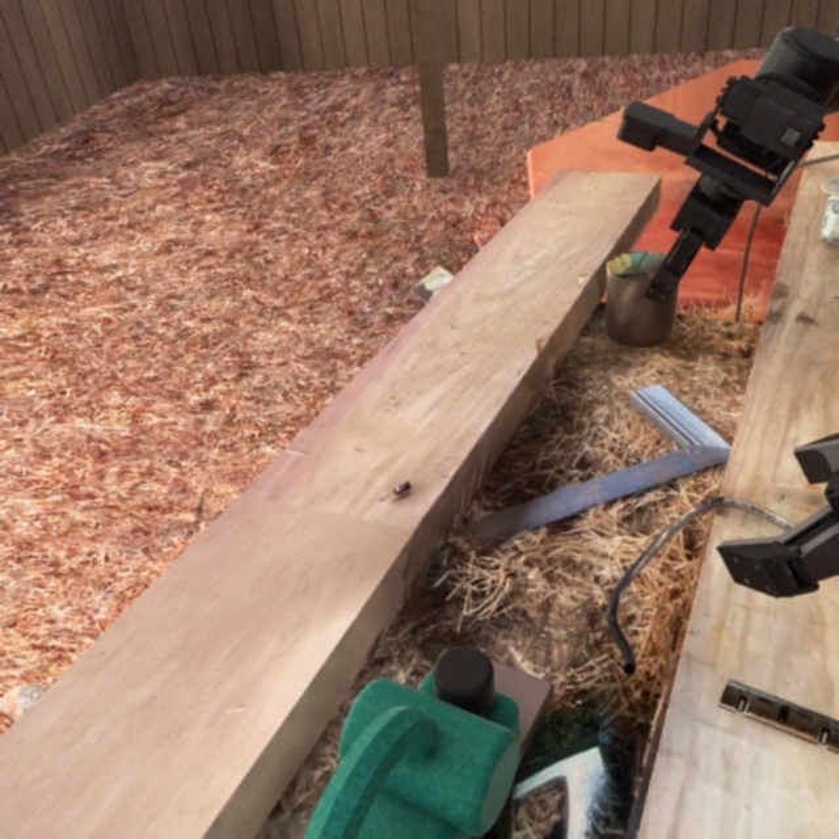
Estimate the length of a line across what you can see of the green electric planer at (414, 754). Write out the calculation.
Physical size ≈ 11.8 cm
Edges: (344, 722), (507, 796)
Apparent size = √((507 - 344)² + (796 - 722)²) = 179 px
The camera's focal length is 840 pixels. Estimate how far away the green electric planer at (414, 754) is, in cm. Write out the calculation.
Distance = focal length · physical size / apparent size = 840 · 11.8 / 179 = 55.4 cm
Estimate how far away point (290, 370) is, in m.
2.636
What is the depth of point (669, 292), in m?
0.920
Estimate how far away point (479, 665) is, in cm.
59.5
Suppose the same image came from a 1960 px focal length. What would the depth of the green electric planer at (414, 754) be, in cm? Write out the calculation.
Distance = focal length · physical size / apparent size = 1960 · 11.8 / 179 = 129.2 cm
